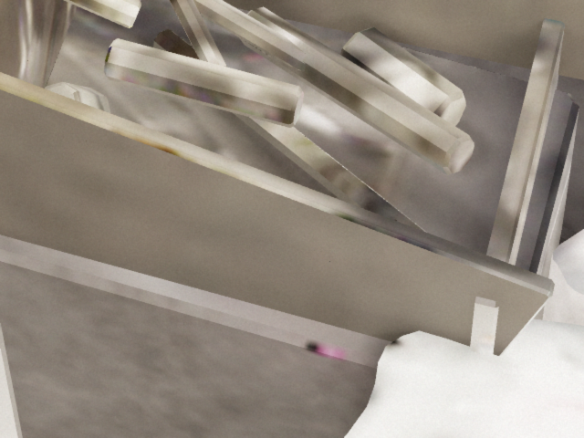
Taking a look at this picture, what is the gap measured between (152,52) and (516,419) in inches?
5.07

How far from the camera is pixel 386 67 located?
0.589 m

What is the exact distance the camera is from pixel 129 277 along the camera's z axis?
56.5 cm

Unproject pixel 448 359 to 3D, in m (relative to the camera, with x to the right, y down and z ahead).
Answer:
(0.038, 0.034, 0.545)

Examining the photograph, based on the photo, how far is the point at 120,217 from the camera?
55.0 cm

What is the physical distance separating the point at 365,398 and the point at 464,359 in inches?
1.30

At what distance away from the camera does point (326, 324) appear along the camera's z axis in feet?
1.832

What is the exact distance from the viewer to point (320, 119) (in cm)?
59.9

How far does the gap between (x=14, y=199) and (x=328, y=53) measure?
0.090 m

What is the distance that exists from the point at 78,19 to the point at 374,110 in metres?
0.100

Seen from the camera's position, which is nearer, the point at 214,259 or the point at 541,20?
the point at 214,259

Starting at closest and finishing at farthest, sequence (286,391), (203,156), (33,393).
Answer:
1. (203,156)
2. (286,391)
3. (33,393)

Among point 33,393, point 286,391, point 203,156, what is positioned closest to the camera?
point 203,156

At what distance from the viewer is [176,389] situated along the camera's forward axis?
0.591m

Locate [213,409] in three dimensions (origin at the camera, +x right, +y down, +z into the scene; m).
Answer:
(-0.021, 0.051, 0.593)

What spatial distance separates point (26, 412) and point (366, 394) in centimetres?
11.3

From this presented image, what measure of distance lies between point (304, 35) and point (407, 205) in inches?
2.07

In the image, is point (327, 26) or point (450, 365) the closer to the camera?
point (450, 365)

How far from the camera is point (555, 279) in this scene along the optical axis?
0.593 metres

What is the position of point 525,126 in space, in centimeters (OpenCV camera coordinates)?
(6.0, -2.4, 56.6)

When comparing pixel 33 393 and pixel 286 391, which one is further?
pixel 33 393

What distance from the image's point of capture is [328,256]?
53.7 cm

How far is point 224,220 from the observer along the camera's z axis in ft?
1.766
